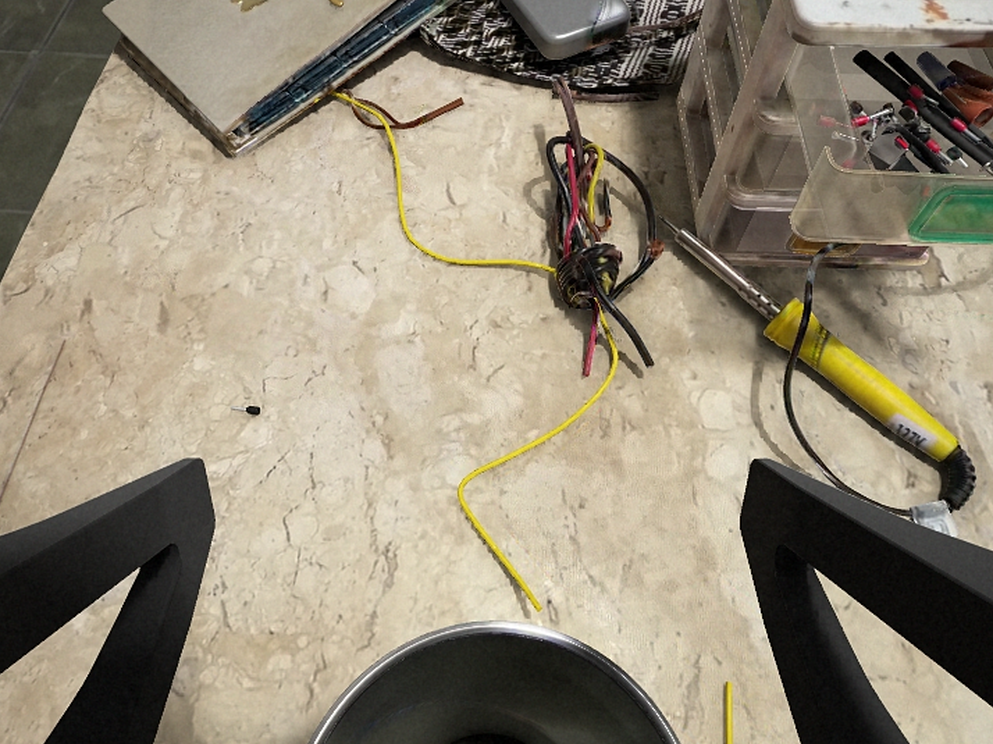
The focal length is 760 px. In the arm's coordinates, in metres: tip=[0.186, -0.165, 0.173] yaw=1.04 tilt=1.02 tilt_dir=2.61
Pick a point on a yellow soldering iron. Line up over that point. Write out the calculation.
Yellow soldering iron: pixel (835, 355)
Going straight down, the gripper lands at: (475, 681)
Offset right in the image ≈ 0.178 m
Offset up in the image ≈ 0.146 m
Image right, in the arm's axes = (cos(yaw), sin(yaw)) = (cos(1.04), sin(1.04)) = (0.506, 0.862)
Image up, in the arm's axes = (-sin(yaw), cos(yaw)) = (-0.862, 0.506)
Move = offset right × image right + offset up × image up = 0.178 × (0.506, 0.862) + 0.146 × (-0.862, 0.506) = (-0.036, 0.227) m
Target = tip + move = (0.186, -0.165) + (-0.036, 0.227) = (0.150, 0.062) m
Length of the move = √((-0.036)² + 0.227²) = 0.230 m
Lined up to begin with (within 0.02 m)? 0.230 ≥ 0.02, so no
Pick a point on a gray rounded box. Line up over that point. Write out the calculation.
Gray rounded box: pixel (561, 17)
Going straight down, the gripper lands at: (475, 681)
Offset right in the image ≈ 0.053 m
Offset up in the image ≈ 0.384 m
Image right, in the arm's axes = (cos(yaw), sin(yaw)) = (cos(1.04), sin(1.04)) = (0.506, 0.862)
Image up, in the arm's axes = (-sin(yaw), cos(yaw)) = (-0.862, 0.506)
Move = offset right × image right + offset up × image up = 0.053 × (0.506, 0.862) + 0.384 × (-0.862, 0.506) = (-0.304, 0.240) m
Target = tip + move = (0.186, -0.165) + (-0.304, 0.240) = (-0.118, 0.075) m
Length of the move = √((-0.304)² + 0.240²) = 0.387 m
Lined up to begin with (within 0.02 m)? 0.387 ≥ 0.02, so no
